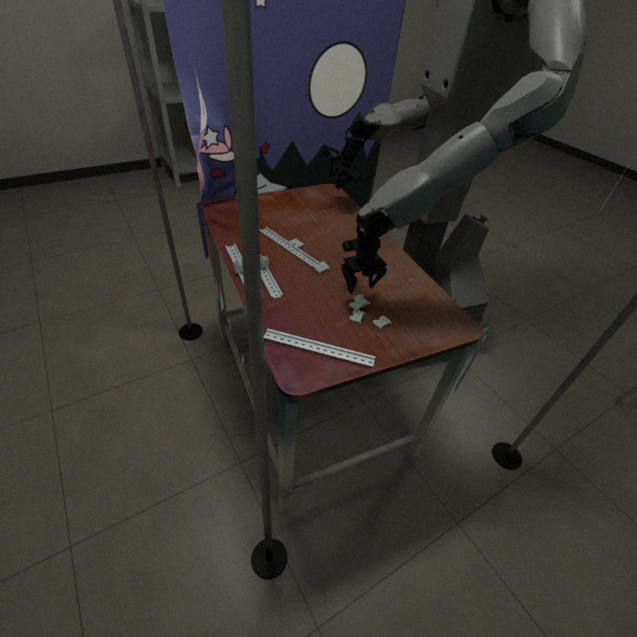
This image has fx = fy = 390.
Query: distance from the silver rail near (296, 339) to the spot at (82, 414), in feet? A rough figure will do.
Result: Around 4 ft
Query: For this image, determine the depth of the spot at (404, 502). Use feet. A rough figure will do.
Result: Around 5 ft
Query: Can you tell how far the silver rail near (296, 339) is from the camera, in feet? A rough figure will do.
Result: Around 3 ft
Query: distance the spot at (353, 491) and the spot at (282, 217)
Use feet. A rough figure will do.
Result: Around 4 ft
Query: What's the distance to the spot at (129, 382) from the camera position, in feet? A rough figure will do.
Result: Around 6 ft
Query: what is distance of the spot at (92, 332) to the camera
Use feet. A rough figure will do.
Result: Around 7 ft
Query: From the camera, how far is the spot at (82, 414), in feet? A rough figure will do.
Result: Around 5 ft
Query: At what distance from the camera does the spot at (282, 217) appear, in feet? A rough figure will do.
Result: Around 5 ft
